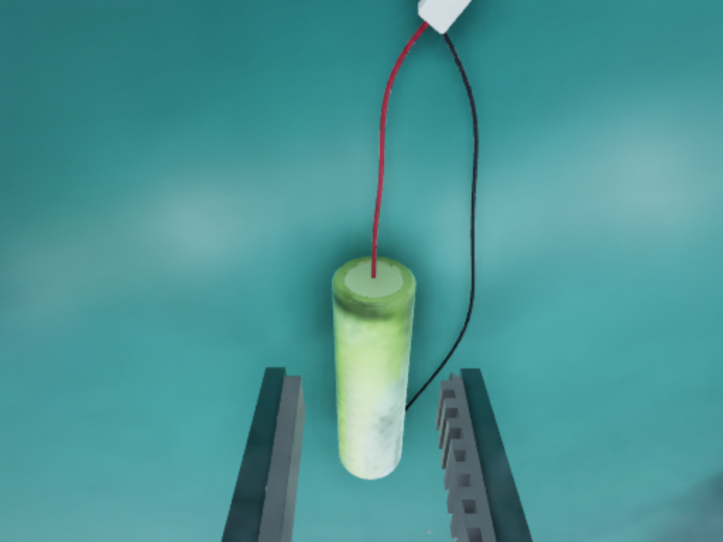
what's the gap in depth from the point at column 650, row 79 to the point at column 568, row 312
In meters, please. Leave out the unit.
=> 0.027
Please tell me the depth of the green tube at column 365, row 343 as seen from the camera. In meters, please. Leave out the unit.
=> 0.085
Let me know the depth of the point at column 511, row 489. In meters, please. Leave out the unit.
=> 0.073
0.2 metres: is the point at column 706, row 247 farther than that from the camera? Answer yes or no.
=> No
